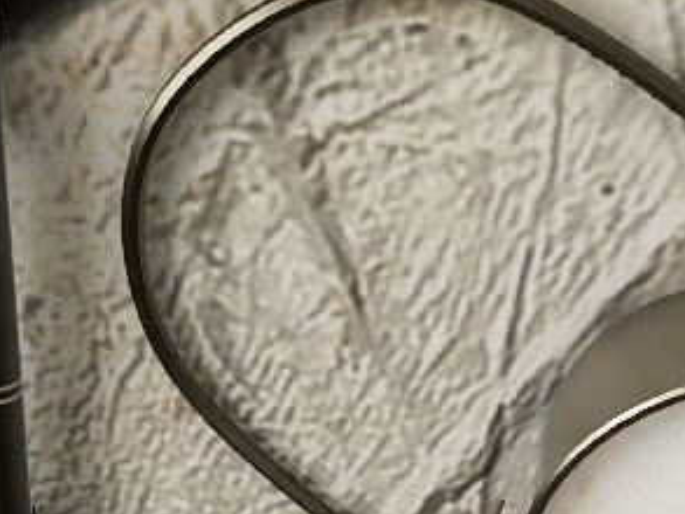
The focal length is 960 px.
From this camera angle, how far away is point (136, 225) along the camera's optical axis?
287mm

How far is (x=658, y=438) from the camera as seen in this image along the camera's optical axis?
216 millimetres

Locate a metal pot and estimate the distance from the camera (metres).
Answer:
(637, 463), 0.220 metres

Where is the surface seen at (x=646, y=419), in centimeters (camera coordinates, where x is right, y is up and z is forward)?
(7.1, -3.8, 21.5)

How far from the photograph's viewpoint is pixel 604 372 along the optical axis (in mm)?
242

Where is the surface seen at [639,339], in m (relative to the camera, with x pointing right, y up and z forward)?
(0.078, -0.021, 0.242)

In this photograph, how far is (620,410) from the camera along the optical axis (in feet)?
0.709

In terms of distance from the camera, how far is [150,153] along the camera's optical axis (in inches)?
10.89

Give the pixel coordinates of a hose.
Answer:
(679, 99)

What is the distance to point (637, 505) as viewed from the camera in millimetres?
225

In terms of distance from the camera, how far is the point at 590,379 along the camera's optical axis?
24.7cm

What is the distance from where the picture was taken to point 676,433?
8.44 inches
